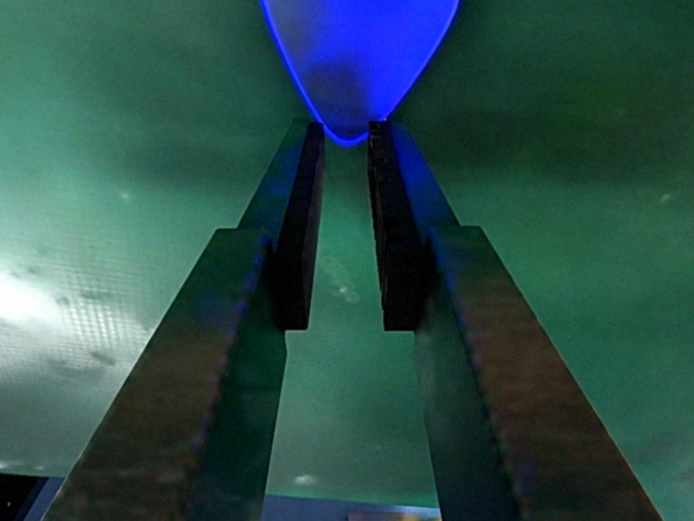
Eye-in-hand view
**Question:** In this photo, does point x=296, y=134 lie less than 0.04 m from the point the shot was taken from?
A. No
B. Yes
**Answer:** A.

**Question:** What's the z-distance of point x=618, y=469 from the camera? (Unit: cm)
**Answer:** 2.2 cm

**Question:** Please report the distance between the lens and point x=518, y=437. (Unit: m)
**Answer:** 0.023 m

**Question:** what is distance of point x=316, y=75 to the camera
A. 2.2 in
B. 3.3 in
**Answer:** B.

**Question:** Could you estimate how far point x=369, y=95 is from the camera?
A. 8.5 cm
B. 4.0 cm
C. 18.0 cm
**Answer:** A.

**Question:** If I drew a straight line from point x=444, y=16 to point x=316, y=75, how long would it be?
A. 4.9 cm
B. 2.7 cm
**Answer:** B.

